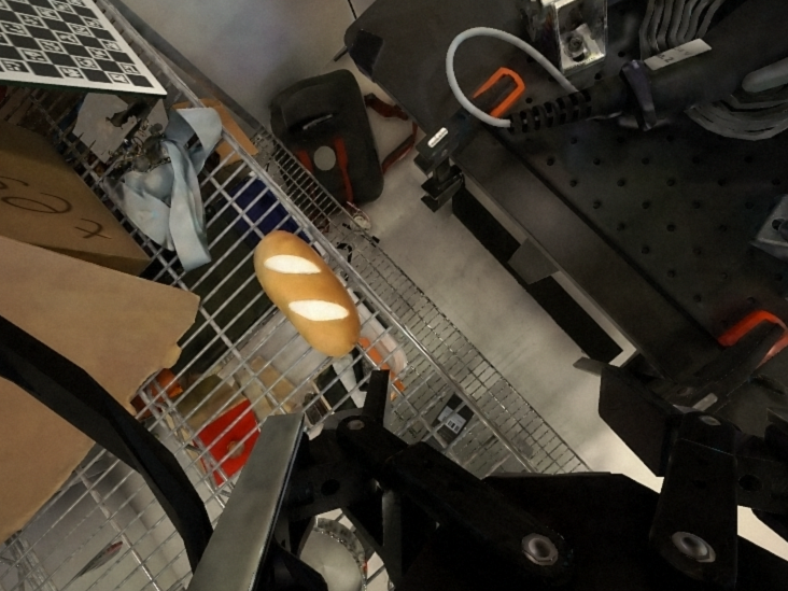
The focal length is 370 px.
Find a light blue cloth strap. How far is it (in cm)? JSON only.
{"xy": [140, 196], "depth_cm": 40.6}
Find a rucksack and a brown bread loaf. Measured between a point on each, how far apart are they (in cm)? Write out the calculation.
Rucksack: pixel (339, 138), depth ≈ 104.9 cm
Brown bread loaf: pixel (296, 296), depth ≈ 32.5 cm
Offset across the image ≈ 43.1 cm
Depth offset = 104.9 − 32.5 = 72.4 cm
Straight-line distance = √(offset across the image² + depth offset²) = √(43.1² + 72.4²) = 84.3 cm
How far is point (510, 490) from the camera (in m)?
0.083
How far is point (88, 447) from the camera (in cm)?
40.0
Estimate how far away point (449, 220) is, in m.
1.079
